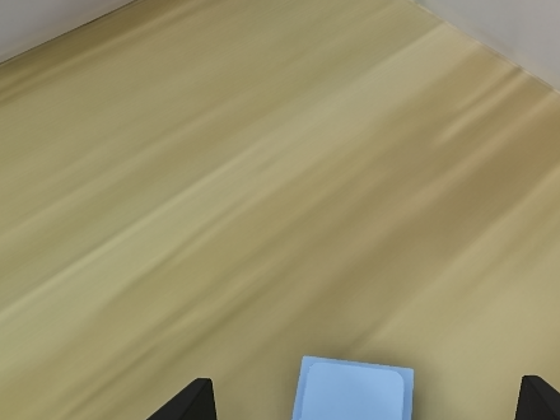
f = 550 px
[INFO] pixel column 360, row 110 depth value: 23.9 cm.
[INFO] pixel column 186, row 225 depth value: 21.3 cm.
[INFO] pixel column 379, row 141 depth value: 22.7 cm.
